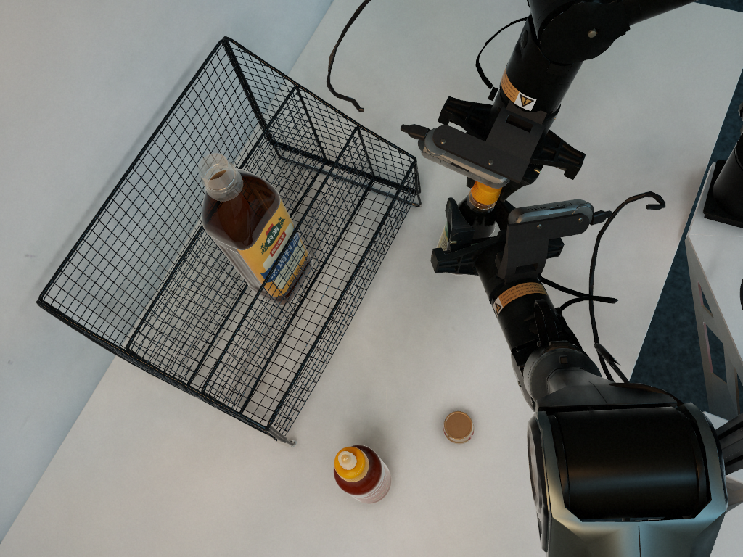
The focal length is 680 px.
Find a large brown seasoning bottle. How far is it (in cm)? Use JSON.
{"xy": [247, 211], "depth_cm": 66.3}
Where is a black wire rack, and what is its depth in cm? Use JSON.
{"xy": [47, 307], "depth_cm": 65.7}
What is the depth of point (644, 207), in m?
0.87
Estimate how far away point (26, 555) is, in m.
0.80
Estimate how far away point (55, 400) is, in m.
0.81
